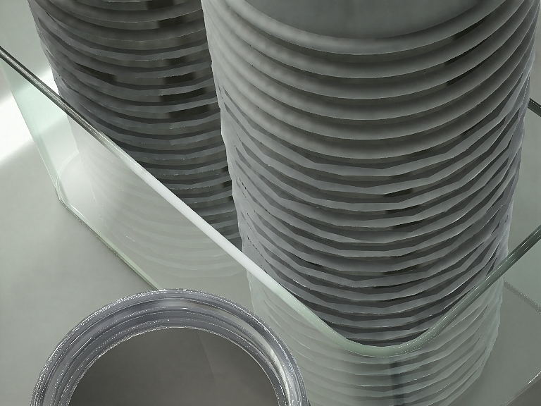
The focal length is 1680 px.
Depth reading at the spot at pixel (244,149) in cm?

45.8

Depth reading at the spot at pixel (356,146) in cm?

42.2

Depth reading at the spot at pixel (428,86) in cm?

39.7

